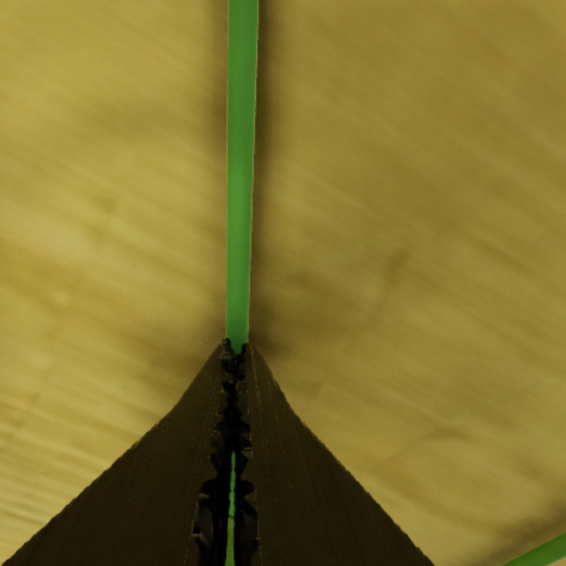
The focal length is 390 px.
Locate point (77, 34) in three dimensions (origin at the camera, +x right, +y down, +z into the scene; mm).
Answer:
(-36, -44, 62)

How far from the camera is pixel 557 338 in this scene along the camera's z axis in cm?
10.3

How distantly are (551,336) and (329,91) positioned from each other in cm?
8.0

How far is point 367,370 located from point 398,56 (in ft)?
0.239

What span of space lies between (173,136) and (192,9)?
22 mm

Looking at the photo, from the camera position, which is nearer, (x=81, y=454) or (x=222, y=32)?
(x=222, y=32)

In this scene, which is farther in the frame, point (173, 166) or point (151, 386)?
point (151, 386)

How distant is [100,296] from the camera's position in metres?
0.090

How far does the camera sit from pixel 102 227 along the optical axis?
81 mm

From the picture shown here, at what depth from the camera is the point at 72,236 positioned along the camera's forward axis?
0.269ft

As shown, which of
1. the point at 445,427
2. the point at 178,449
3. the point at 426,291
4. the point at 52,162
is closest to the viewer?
the point at 178,449

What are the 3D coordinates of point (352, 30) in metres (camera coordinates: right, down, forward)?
(0.012, -0.044, 0.065)

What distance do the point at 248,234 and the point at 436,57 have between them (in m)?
0.046

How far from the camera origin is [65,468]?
12.3cm

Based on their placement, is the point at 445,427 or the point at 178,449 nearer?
the point at 178,449

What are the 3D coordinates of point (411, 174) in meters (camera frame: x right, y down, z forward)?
(0.025, -0.022, 0.079)

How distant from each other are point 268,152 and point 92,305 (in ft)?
0.184

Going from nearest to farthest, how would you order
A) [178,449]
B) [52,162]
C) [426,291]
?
1. [178,449]
2. [52,162]
3. [426,291]

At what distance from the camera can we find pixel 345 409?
0.113 meters

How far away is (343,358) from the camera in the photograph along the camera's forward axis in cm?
10.3

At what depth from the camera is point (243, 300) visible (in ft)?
0.266

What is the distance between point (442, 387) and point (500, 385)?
0.049 ft

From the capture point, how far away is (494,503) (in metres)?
0.137
